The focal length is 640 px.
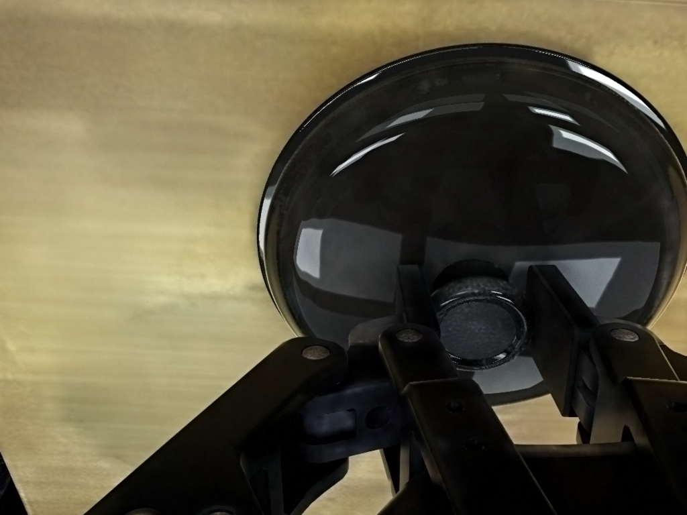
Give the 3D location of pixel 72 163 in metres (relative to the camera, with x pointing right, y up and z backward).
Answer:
(-0.076, 0.026, -0.181)

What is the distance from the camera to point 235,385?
0.359 feet

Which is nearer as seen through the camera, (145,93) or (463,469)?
(463,469)

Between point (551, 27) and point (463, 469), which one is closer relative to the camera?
point (463, 469)

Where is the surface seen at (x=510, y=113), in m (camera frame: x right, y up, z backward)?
(0.038, 0.033, -0.148)

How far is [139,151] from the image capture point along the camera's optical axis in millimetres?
178

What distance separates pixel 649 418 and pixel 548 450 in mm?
15

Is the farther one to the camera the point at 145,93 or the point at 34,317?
the point at 34,317

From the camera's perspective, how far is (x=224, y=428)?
98 mm

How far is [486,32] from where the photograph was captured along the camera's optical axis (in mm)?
157

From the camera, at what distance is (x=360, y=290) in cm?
18.0

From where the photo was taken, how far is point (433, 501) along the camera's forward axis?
0.09 meters

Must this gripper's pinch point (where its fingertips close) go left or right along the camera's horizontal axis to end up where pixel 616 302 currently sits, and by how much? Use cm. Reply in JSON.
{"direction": "right", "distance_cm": 4.0}

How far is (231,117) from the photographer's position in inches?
6.76

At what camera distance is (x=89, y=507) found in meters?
0.29

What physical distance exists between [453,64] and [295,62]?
40 mm

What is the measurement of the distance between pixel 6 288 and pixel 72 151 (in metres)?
0.06

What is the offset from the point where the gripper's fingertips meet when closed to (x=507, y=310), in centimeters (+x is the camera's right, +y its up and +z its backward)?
(0.6, -0.2, 1.4)

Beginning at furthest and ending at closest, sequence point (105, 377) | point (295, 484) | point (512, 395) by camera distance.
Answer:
point (105, 377) → point (512, 395) → point (295, 484)

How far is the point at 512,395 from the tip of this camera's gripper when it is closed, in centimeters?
4.8

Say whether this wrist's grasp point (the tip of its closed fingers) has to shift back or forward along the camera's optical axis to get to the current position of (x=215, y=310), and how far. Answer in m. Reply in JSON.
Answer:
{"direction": "forward", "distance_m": 0.043}

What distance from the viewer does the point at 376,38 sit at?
159 millimetres

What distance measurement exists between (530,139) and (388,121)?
3.4cm

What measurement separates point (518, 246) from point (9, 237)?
0.15 meters

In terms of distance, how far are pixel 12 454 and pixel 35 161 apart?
146 millimetres

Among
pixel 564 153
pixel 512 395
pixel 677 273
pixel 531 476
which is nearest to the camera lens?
pixel 531 476

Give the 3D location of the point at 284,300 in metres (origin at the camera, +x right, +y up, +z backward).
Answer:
(-0.017, -0.013, -0.189)
